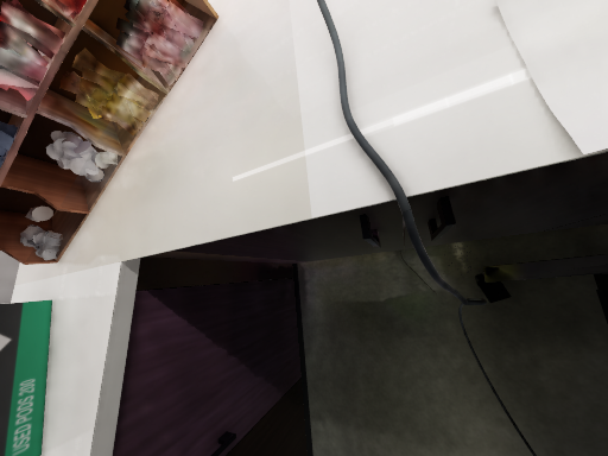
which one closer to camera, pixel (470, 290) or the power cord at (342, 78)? the power cord at (342, 78)
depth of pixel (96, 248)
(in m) 0.45m
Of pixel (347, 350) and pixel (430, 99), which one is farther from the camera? pixel (347, 350)
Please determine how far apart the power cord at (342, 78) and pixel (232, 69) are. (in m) 0.23m
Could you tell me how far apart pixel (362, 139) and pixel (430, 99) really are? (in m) 0.07m
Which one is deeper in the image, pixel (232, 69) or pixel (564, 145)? pixel (232, 69)
